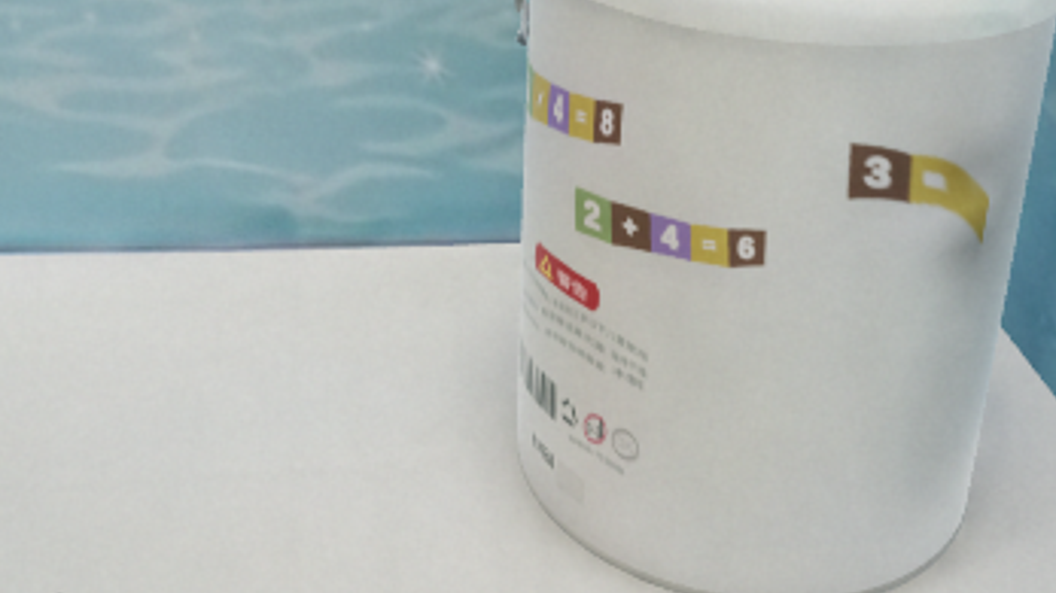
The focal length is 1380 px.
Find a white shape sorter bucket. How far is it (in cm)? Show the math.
Location: (783, 339)
Edges: (520, 277), (1000, 319)
Size in the image = √((1000 - 520)² + (319 - 277)²) = 482 px
Physical size ≈ 16.2 cm
Distance = focal length × physical size / size in the image = 1380 × 16.2 / 482 = 46.4 cm
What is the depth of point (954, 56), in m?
0.393
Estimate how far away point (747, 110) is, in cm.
39.6
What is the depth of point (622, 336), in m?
0.446
